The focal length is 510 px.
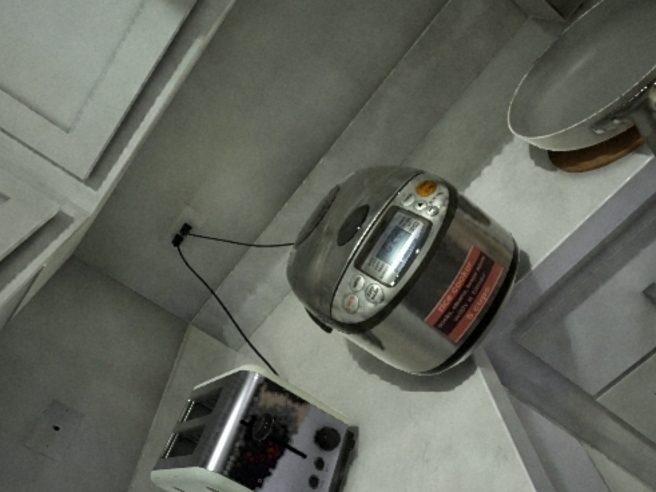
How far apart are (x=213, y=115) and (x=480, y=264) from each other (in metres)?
0.817

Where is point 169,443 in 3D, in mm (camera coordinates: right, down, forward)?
(-237, 293, 763)

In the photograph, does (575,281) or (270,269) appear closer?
(575,281)

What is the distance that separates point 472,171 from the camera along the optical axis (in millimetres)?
895

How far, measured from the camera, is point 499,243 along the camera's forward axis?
0.581 meters

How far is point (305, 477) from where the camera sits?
64.3 centimetres

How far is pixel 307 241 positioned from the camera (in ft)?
2.235

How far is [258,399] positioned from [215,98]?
29.82 inches

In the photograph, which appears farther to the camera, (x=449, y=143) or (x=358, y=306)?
(x=449, y=143)

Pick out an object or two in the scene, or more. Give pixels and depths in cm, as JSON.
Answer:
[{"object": "rice cooker", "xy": [392, 294], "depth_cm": 54.4}, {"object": "wall socket", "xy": [177, 222], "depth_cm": 128.6}, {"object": "toaster", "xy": [285, 459], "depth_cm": 63.8}, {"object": "pan", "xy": [624, 79], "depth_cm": 66.2}]

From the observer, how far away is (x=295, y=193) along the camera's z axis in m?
1.247

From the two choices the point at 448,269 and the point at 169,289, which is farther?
the point at 169,289

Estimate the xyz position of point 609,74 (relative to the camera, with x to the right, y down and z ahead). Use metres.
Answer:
(0.379, -0.231, 0.696)

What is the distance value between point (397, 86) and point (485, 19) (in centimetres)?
22.5

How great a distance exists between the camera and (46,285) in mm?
1185

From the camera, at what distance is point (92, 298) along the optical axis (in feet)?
4.113

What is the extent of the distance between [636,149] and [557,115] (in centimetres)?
16.9

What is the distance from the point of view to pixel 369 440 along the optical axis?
0.693 m
